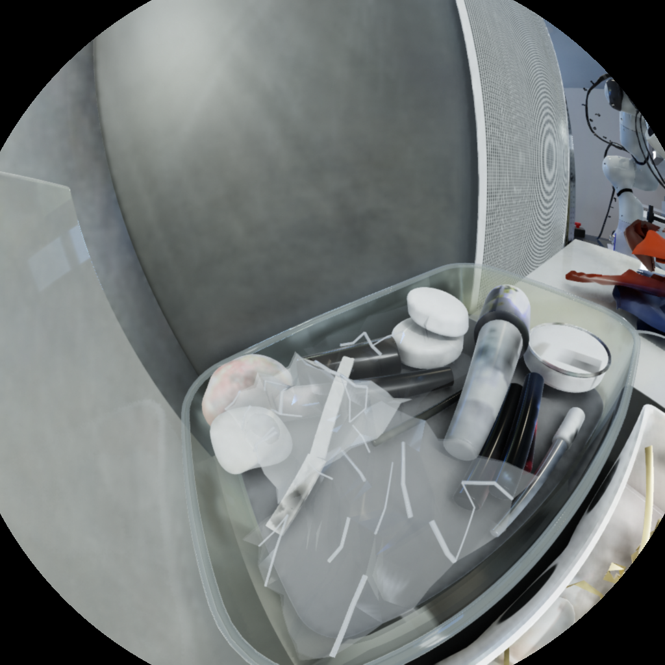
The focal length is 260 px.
[INFO] real distance the dark cosmetic tube @ (528,414) to the small clear wrapper @ (289,412): 9 cm.
[INFO] the large clear wrapper @ (336,573) compared to point (550,412), nearer: The large clear wrapper @ (336,573).
[INFO] the large clear wrapper @ (336,573) to point (406,183) straight line: 20 cm.
[INFO] point (270,70) to the slim cosmetic applicator @ (560,443) straight line: 22 cm.
[INFO] range to the small clear wrapper @ (289,412): 9 cm.
